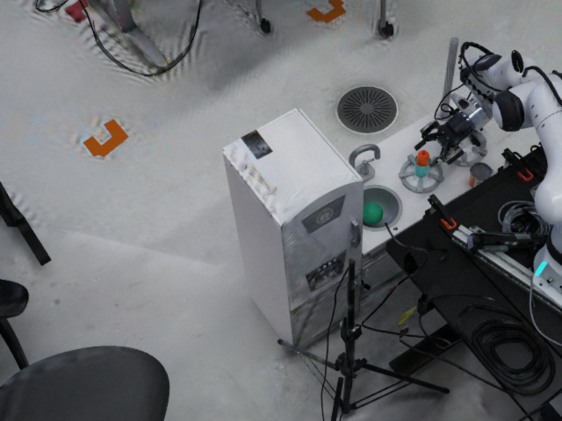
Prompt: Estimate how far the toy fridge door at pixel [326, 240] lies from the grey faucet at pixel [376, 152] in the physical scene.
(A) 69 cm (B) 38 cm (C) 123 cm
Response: (B)

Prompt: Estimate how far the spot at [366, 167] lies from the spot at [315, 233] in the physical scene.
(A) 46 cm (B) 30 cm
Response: (A)

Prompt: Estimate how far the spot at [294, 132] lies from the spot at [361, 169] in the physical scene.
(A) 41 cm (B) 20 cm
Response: (A)

